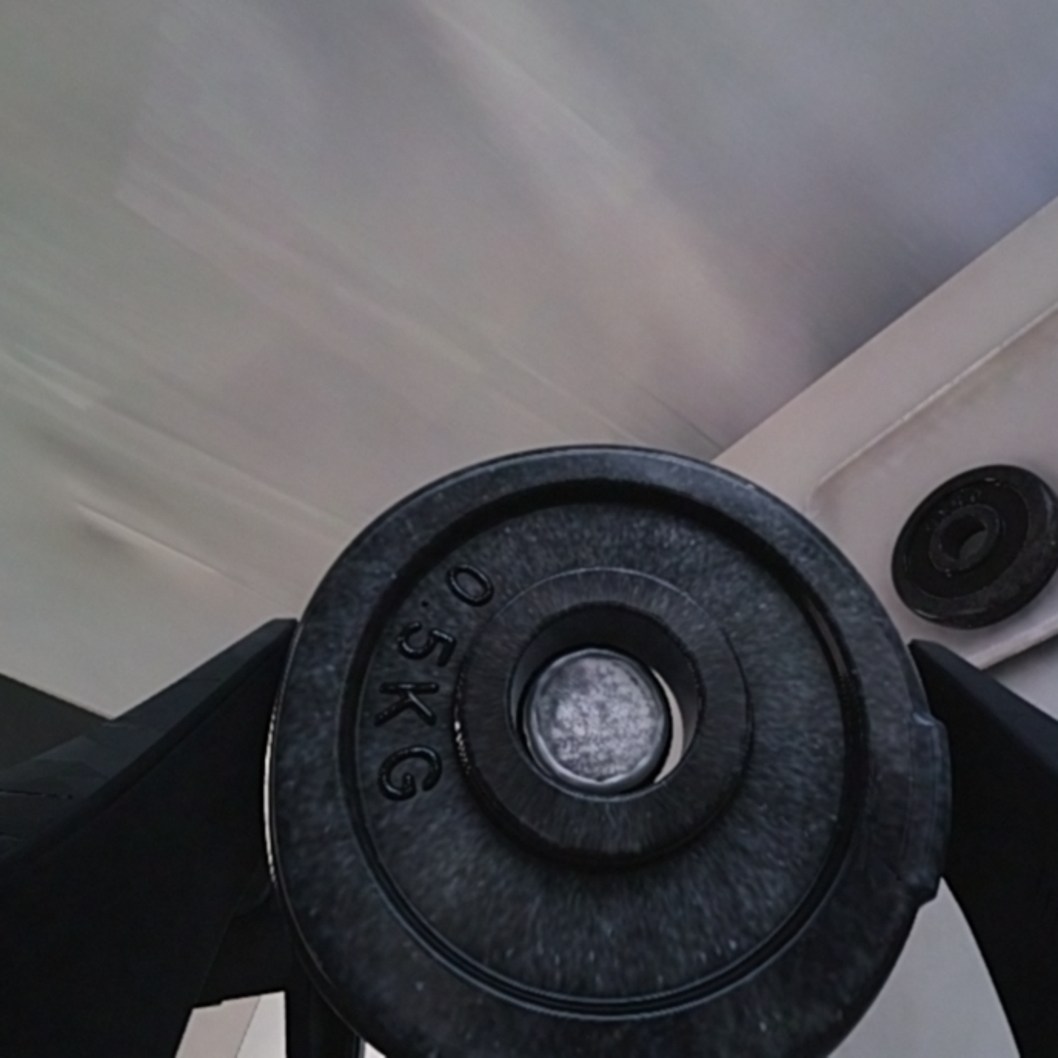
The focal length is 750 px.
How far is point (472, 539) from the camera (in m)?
0.121
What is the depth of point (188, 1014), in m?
0.089
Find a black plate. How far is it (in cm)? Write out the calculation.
Position in the image: (544, 924)
Opposite edges: (267, 750), (950, 750)
Size in pixels = 950 - 267 = 683 px
True size ≈ 9.0 cm
Distance = focal length · true size / size in pixels = 750 · 9.0 / 683 = 9.9 cm
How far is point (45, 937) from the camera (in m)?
0.064
